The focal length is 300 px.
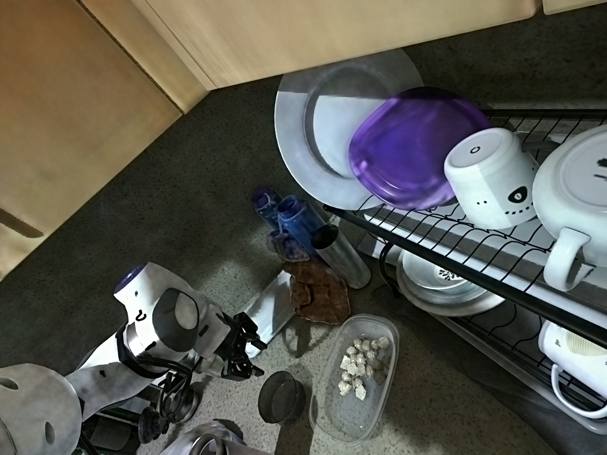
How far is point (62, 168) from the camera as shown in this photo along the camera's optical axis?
0.44 metres

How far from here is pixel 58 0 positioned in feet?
1.25

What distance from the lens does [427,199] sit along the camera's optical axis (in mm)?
418

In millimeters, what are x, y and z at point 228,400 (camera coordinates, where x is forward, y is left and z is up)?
(814, 203, -469)

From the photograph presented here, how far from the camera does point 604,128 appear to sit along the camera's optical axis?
0.25 metres

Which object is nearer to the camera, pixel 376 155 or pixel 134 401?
pixel 376 155

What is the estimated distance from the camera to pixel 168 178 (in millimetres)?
791

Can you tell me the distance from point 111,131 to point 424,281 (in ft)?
1.97

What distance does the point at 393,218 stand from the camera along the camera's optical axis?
0.53m

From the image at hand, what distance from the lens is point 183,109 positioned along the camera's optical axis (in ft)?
1.60

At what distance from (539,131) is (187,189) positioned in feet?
2.53

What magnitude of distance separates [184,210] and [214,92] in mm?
322

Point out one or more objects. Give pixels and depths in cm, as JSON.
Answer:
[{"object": "white cup", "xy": [493, 155], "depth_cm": 31.4}, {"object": "clear plastic container", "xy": [357, 417], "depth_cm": 60.0}, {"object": "black dish rack", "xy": [513, 296], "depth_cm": 27.1}]

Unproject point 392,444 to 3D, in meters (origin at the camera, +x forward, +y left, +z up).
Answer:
(0.540, -0.161, -0.390)

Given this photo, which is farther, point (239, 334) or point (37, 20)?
point (239, 334)

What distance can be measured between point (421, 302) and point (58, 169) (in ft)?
2.08

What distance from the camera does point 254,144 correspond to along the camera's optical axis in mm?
862

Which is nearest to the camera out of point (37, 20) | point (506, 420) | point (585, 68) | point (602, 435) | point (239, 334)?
point (585, 68)
